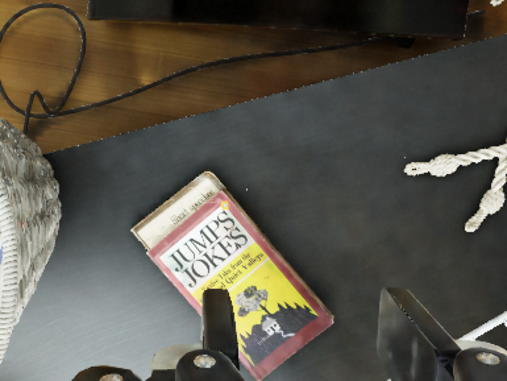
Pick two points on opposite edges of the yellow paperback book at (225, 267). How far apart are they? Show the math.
Physical span ≈ 17.8 cm
Edges: (185, 220), (297, 351)
Apparent span = √((297 - 185)² + (351 - 220)²) = 172 px
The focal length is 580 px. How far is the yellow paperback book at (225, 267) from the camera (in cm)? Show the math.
Depth = focal length × physical span / apparent span = 580 × 17.8 / 172 = 60.0 cm
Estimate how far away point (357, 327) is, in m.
0.621
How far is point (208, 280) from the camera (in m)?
0.590
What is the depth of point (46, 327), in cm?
62.5
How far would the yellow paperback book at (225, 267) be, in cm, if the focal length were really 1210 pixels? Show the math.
Depth = focal length × physical span / apparent span = 1210 × 17.8 / 172 = 125.2 cm
